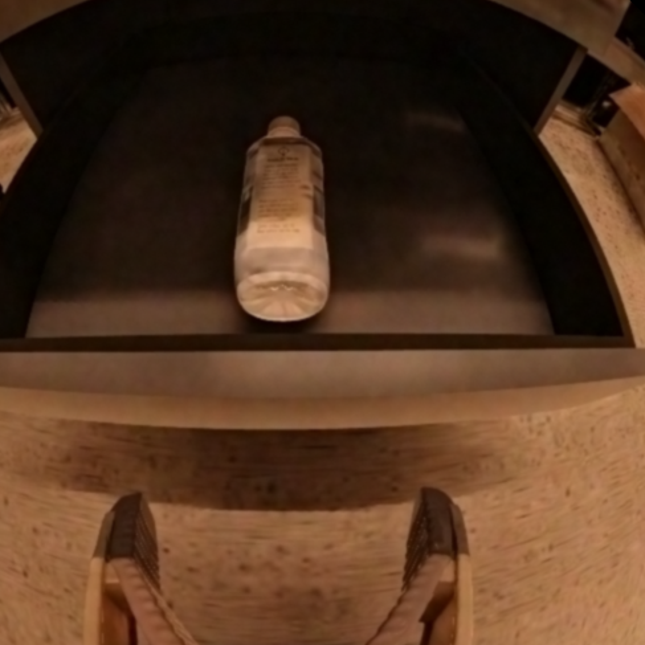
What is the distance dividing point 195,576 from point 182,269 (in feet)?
1.147

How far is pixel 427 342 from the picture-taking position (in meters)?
0.163

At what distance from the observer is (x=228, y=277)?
0.256 m

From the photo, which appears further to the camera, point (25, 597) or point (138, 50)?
point (138, 50)

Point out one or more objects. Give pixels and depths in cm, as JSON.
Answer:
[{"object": "plastic bottle", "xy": [281, 269], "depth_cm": 18.8}, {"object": "drawer", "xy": [469, 331], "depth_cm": 25.7}, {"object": "open carton", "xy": [608, 145], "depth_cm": 77.6}]

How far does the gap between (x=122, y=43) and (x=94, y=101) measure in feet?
0.516

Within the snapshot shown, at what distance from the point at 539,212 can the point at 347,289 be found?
8.57 inches

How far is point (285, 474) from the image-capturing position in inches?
14.17

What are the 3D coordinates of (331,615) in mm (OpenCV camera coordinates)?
(21, 346, 292)

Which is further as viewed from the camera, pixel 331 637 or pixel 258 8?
pixel 258 8

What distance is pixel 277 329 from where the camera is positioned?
24.2cm

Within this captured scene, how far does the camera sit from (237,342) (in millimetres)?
154

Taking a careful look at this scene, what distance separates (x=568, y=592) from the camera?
0.304m

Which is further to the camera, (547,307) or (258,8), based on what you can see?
(258,8)

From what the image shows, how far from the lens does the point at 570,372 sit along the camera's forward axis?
0.143 metres

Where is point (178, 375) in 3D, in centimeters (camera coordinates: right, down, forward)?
(-5.8, 2.1, 12.5)

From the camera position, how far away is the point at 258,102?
1.192ft

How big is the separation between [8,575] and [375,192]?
28.50 inches
